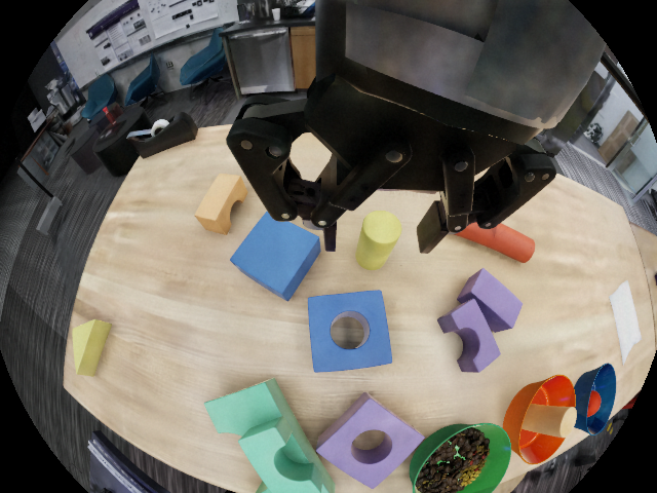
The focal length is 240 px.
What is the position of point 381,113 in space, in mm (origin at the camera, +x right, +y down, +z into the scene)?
(16, -40, 63)

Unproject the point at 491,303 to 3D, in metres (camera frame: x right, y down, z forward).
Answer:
(0.185, 0.065, 0.221)

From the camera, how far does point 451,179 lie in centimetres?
7.8

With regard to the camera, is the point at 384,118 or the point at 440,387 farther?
the point at 440,387

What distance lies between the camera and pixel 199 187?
34.5 cm

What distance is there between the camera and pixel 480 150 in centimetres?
7.0

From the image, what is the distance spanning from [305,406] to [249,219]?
24.7cm

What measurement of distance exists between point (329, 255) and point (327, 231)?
6.23 inches

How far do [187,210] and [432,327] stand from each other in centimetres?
38.5

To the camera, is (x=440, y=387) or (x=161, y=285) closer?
(x=440, y=387)

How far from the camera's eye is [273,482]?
0.120 m

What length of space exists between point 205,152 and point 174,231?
17.2cm

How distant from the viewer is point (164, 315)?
254mm

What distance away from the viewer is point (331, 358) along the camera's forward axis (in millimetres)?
204

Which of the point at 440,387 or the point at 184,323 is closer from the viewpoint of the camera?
the point at 440,387

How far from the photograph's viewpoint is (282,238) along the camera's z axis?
0.258 m

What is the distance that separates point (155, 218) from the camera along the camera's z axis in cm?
32.2
